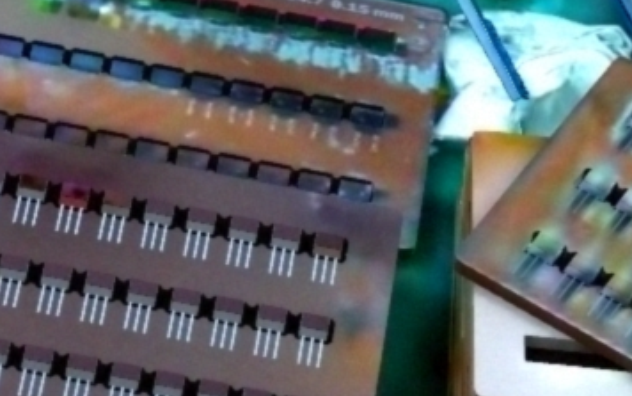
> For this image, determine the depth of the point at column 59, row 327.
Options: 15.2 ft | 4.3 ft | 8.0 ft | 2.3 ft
8.0 ft
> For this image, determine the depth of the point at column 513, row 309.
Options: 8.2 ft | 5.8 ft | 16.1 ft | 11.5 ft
8.2 ft
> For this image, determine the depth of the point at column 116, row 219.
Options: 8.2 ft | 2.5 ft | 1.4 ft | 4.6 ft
8.2 ft
